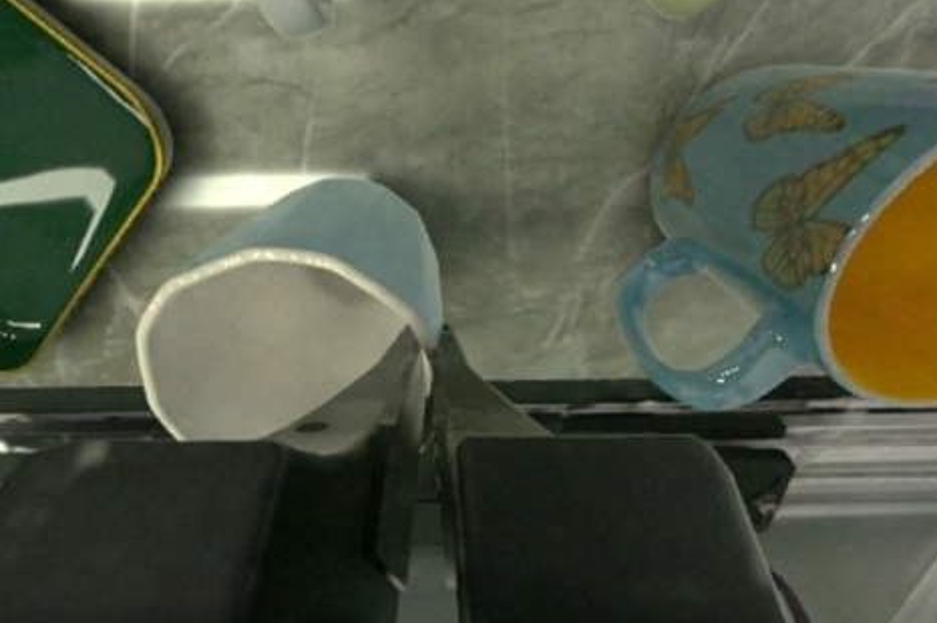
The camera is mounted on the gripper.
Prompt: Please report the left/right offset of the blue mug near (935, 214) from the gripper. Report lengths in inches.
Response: Right 7.1 inches

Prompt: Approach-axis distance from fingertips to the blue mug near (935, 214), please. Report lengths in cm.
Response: 3.8 centimetres

